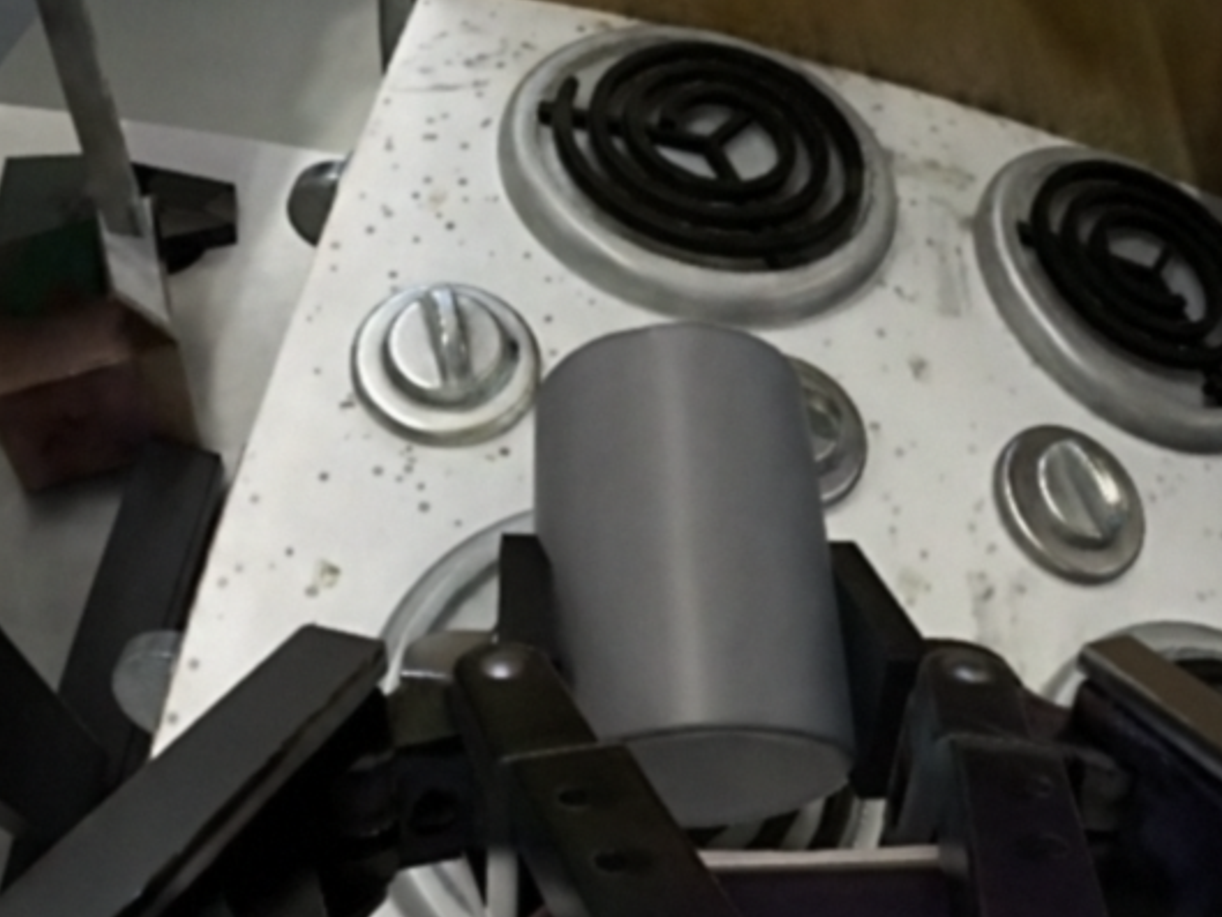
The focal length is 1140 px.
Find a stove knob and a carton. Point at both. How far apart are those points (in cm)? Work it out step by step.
Stove knob: pixel (426, 352), depth ≈ 30.1 cm
Carton: pixel (91, 382), depth ≈ 80.0 cm
Difference in the image plane ≈ 32.4 cm
Depth difference = 80.0 - 30.1 = 49.9 cm
Distance = sqrt(difference in the image plane^2 + depth difference^2) = sqrt(32.4^2 + 49.9^2) = 59.5 cm
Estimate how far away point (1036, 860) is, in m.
0.09
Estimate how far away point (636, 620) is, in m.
0.14
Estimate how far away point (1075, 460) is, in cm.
30.6
